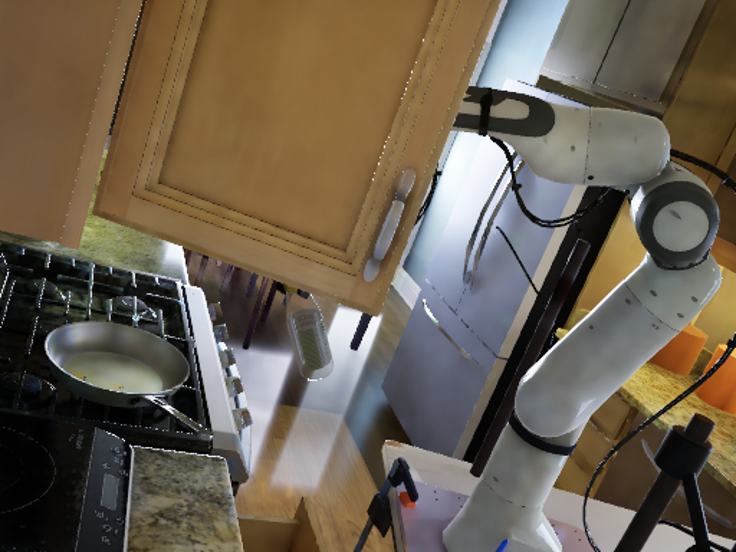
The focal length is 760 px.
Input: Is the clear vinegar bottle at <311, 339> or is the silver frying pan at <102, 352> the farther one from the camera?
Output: silver frying pan
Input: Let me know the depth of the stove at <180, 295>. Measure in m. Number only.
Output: 1.93
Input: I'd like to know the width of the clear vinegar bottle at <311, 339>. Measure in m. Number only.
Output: 0.05
